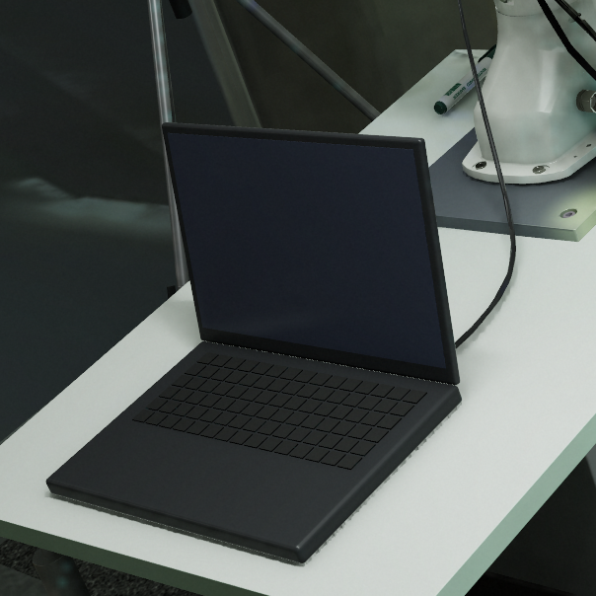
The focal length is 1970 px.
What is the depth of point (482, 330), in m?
1.83
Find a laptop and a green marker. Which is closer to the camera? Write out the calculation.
Laptop: at (272, 253), depth ≈ 184.5 cm
Green marker: at (461, 89), depth ≈ 228.4 cm
Comparison: 184.5 < 228.4
Closer to the camera: laptop
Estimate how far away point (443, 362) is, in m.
1.73
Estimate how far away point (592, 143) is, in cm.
201.9
